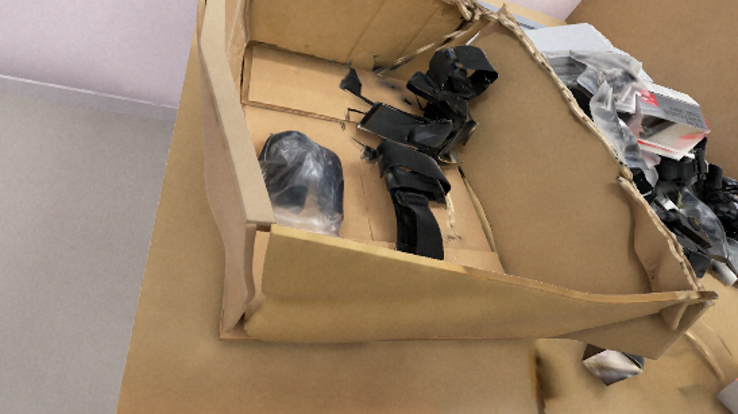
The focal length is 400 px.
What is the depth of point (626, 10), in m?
1.102
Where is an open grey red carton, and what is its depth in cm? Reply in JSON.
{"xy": [675, 117], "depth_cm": 60.3}
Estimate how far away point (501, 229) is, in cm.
48.1
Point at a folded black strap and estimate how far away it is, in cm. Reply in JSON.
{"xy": [416, 138], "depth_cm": 49.6}
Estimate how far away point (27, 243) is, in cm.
99.7
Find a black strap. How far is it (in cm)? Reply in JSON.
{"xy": [427, 242], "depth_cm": 40.1}
